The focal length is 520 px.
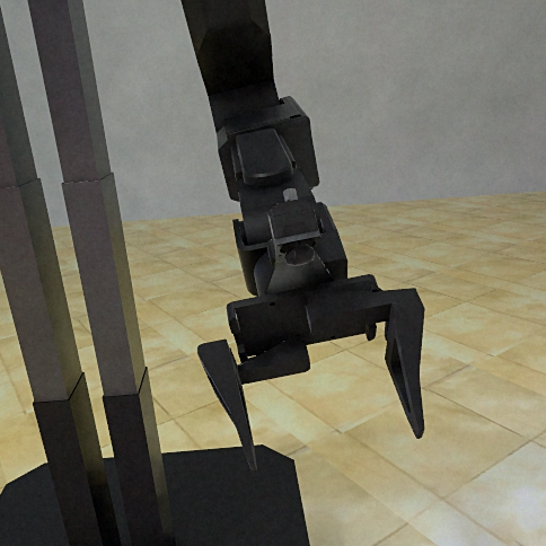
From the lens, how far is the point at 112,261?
636 mm

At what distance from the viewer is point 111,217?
640mm

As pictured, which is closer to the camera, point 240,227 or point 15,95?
point 240,227

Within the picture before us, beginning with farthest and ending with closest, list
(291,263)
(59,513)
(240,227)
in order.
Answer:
(59,513) > (240,227) > (291,263)

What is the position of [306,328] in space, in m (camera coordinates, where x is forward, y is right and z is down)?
(0.379, 0.024, 0.041)

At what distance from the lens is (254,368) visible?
14.47 inches

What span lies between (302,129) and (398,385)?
1.086 feet

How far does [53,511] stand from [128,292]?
21.93 inches

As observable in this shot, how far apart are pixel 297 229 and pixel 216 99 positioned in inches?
16.83

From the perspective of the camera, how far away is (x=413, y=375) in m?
0.317

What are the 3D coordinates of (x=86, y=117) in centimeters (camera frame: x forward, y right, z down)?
(58.7, -20.7, -17.2)

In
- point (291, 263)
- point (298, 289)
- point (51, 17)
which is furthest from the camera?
point (51, 17)

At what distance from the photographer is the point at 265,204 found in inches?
16.14

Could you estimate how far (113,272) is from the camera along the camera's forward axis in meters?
0.640

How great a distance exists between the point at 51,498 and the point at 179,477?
10.08 inches

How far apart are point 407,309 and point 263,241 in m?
0.123

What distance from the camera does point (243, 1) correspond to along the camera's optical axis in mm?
539

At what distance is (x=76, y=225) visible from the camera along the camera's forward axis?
2.031 feet

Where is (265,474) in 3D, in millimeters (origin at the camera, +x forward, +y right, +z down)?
(1041, -14, 409)

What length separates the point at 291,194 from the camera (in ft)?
1.024

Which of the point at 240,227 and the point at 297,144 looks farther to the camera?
the point at 297,144

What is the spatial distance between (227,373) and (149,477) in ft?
1.639

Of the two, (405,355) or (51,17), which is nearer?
(405,355)
